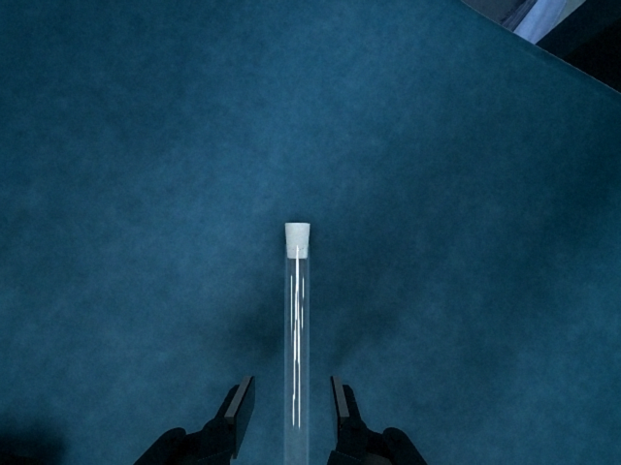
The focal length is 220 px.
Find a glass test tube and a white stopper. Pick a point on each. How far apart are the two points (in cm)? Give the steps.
Glass test tube: pixel (293, 321), depth ≈ 16.2 cm
White stopper: pixel (293, 233), depth ≈ 16.4 cm
Gap in the image plane ≈ 6.5 cm
Depth gap = 16.4 - 16.2 = 0.2 cm
Distance = √(gap in the image plane² + depth gap²) = √(6.5² + 0.2²) = 6.5 cm
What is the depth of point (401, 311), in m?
0.183
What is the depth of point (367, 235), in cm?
18.4
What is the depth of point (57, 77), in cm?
18.5
